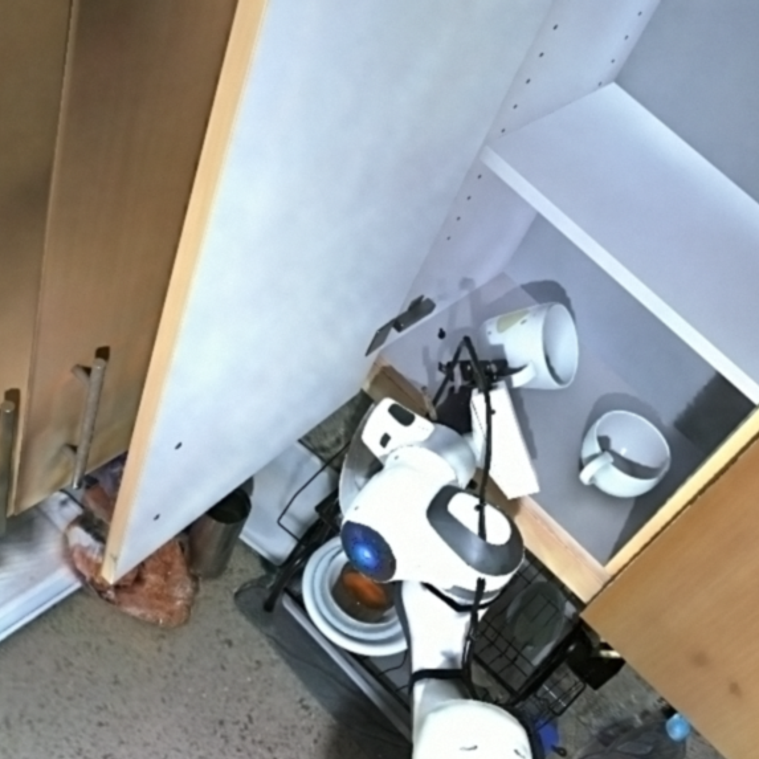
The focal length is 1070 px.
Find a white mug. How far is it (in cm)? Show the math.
Pixel: (541, 338)
Opposite edges: (520, 310), (533, 387)
Apparent size = sqrt((533 - 520)**2 + (387 - 310)**2) = 78 px
Physical size ~ 9.8 cm
Distance from the camera = focal length * physical size / apparent size = 1070 * 9.8 / 78 = 134.4 cm
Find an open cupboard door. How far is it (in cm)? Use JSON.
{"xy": [297, 123], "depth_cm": 72.6}
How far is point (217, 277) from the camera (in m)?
0.795
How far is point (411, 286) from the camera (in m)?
1.259
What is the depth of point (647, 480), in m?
1.291
